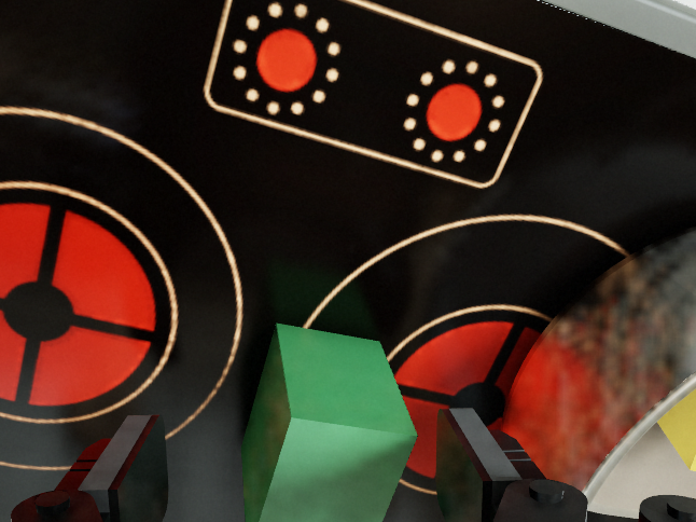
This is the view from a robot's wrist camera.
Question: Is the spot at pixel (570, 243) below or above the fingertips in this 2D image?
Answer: The spot at pixel (570, 243) appears above the fingertips in the 2D image.

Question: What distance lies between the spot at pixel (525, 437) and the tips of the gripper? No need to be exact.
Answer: Looks like 5 centimeters.

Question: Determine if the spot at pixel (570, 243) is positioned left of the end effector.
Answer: Nope.

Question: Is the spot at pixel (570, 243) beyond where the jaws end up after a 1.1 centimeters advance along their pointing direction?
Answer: Yep.

